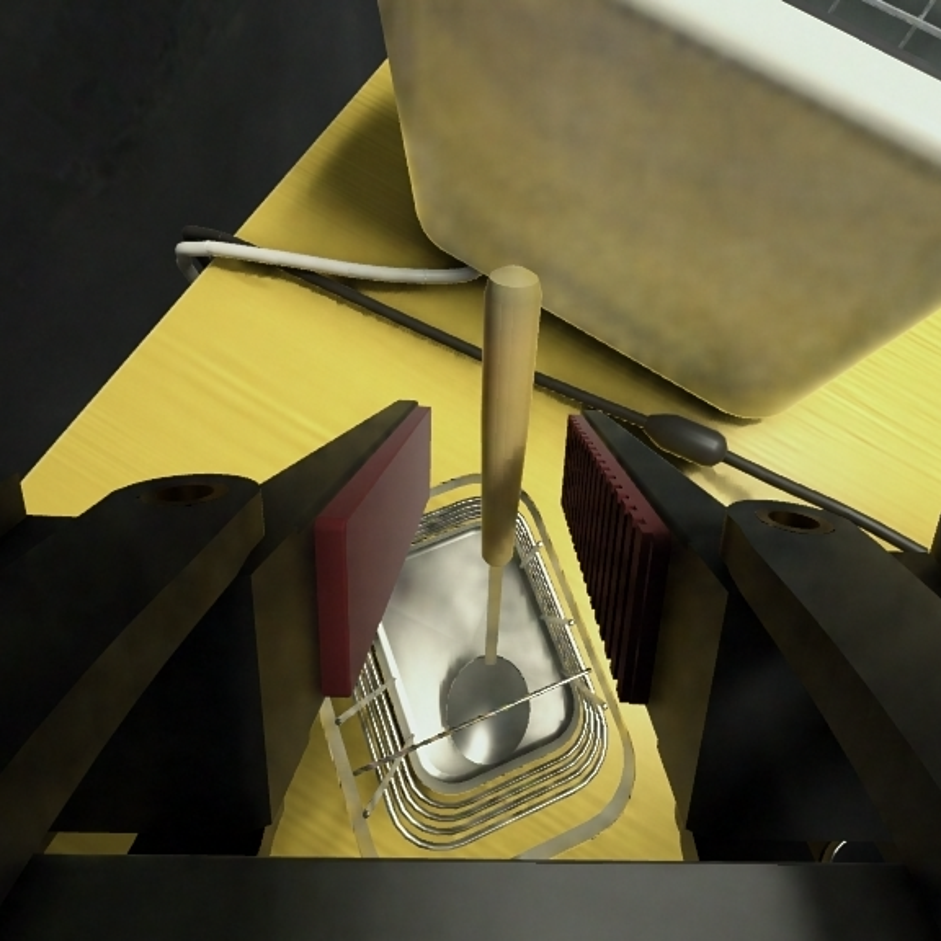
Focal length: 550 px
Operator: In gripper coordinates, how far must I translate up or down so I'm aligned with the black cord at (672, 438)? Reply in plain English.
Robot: The TCP, moving up or down in the gripper's own frame to center on the black cord at (672, 438), needs to go 24 millimetres down.
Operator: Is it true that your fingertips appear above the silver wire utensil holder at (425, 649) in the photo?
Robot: Yes.
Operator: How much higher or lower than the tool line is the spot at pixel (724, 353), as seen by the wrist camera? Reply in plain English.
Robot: Target offset 15 millimetres up.
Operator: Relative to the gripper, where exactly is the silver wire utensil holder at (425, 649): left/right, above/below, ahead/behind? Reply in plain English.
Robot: Looks like 33 millimetres to the left, 107 millimetres down and 87 millimetres forward.
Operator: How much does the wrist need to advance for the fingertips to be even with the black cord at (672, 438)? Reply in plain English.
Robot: Something like 120 millimetres.
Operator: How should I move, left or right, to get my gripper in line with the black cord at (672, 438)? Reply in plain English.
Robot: Right, no doubt.
